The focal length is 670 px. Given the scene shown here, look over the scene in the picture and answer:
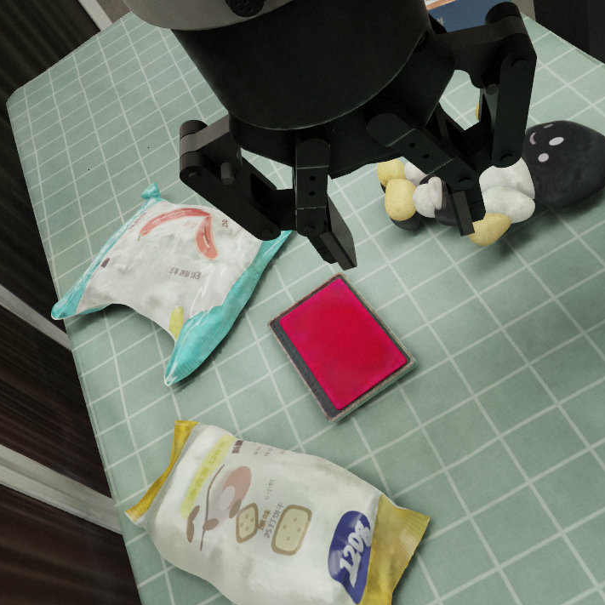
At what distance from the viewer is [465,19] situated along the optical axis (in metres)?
0.702

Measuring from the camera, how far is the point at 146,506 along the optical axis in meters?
0.532

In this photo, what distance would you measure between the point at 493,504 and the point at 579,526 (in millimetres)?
55

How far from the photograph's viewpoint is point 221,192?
0.877ft

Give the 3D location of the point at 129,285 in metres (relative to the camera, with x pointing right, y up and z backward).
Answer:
(-0.172, 0.017, -0.664)

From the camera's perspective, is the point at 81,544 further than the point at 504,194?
Yes

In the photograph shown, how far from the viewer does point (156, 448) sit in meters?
0.593

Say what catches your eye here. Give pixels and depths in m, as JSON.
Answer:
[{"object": "flat red rectangular box", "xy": [334, 373], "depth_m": 0.547}]

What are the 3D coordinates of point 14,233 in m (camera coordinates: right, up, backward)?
(-0.577, 0.138, -1.343)

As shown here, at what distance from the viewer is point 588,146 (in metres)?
0.527

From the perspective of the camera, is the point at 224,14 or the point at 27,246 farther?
the point at 27,246

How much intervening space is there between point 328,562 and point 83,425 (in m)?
0.813

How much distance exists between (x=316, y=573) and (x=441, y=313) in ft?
0.761

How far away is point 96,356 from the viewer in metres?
0.684

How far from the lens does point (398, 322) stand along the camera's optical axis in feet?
1.852

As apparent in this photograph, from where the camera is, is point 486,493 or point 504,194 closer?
point 486,493

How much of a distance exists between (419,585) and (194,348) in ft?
0.920

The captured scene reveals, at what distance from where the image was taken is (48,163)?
3.003 feet
